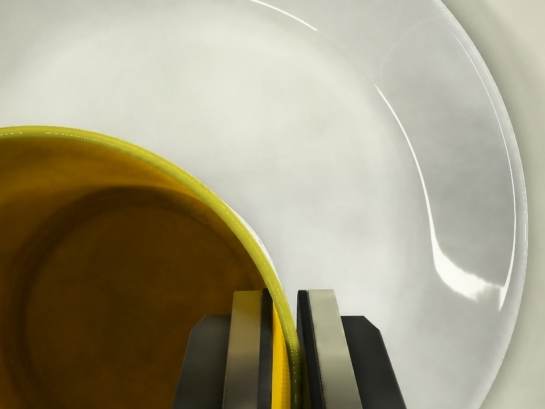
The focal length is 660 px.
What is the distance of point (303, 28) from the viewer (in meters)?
0.195

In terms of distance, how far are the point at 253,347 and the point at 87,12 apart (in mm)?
135

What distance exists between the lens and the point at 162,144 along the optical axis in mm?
196

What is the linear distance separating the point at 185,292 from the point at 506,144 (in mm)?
97

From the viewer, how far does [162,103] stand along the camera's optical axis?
7.74 inches

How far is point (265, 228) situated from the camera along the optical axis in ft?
0.643

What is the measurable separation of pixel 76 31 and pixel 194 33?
0.035 meters

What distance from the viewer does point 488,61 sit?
20.1 centimetres

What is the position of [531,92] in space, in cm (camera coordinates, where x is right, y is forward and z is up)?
(7.8, 20.1, 3.4)

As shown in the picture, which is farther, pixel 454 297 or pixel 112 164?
pixel 454 297

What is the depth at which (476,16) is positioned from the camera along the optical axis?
202mm

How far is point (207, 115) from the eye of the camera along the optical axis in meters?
0.196

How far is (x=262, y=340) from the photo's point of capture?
0.098 m

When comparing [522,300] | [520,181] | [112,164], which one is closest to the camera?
[112,164]

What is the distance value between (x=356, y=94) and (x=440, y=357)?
0.079 metres

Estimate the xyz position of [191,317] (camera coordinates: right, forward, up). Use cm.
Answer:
(-2.3, 18.6, -3.2)

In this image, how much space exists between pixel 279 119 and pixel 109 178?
0.058 metres

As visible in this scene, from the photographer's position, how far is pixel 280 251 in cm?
19.6

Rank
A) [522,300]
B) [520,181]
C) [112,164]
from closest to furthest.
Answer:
[112,164]
[520,181]
[522,300]

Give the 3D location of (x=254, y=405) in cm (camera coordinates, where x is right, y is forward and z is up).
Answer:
(-0.2, 8.4, -2.5)

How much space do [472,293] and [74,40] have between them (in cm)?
13.7
